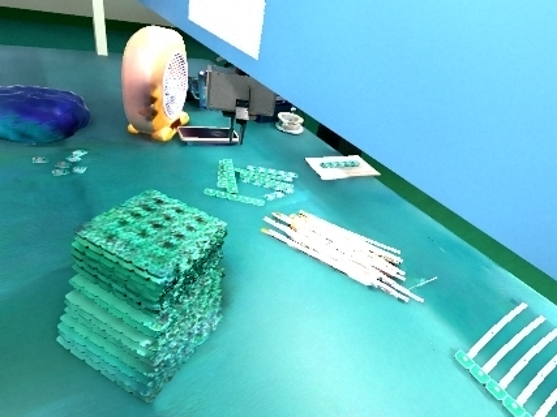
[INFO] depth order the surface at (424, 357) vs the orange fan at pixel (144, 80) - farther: The orange fan at pixel (144, 80)
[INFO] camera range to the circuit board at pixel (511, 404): 50.7 centimetres
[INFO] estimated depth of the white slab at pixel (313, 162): 108.1 centimetres
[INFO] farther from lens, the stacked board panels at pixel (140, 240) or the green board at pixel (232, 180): The green board
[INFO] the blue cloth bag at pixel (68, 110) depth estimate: 95.5 centimetres
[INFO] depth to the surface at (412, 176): 34.5 centimetres
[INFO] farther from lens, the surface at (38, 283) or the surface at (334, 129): The surface at (38, 283)
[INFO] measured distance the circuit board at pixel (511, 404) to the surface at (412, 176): 42.5 centimetres
